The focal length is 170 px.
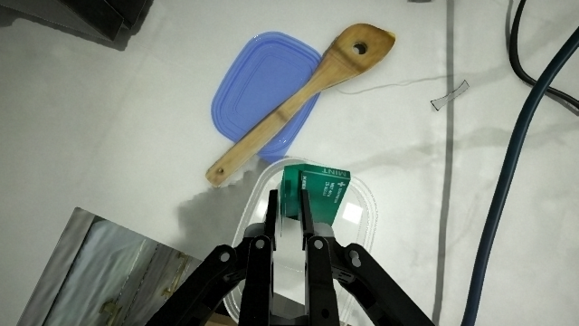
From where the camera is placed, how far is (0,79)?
239 millimetres

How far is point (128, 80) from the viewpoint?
23.8 cm

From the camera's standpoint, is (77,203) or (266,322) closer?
(266,322)

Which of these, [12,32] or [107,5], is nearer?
[107,5]

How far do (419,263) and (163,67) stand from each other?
422mm

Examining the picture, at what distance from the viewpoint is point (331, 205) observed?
0.171 metres

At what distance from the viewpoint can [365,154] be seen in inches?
8.87

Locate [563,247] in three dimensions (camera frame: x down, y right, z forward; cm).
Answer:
(10.4, 33.8, 21.2)

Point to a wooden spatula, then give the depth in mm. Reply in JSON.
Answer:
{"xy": [334, 67], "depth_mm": 219}

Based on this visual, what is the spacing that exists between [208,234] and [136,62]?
0.258 meters

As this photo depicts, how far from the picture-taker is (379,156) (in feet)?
0.738

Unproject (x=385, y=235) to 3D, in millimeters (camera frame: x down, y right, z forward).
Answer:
(91, 121, 215)

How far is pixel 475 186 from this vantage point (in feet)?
0.722

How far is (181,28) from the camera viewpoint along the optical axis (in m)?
0.244

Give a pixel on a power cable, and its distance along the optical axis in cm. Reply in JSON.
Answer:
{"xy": [499, 199], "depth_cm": 17.1}

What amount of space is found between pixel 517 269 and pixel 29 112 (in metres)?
0.664

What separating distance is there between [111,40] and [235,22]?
0.502 feet

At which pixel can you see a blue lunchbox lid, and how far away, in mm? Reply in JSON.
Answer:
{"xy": [245, 101], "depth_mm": 224}

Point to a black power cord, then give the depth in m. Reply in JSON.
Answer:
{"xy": [517, 70], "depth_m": 0.230}

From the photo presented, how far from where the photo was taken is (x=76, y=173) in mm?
226
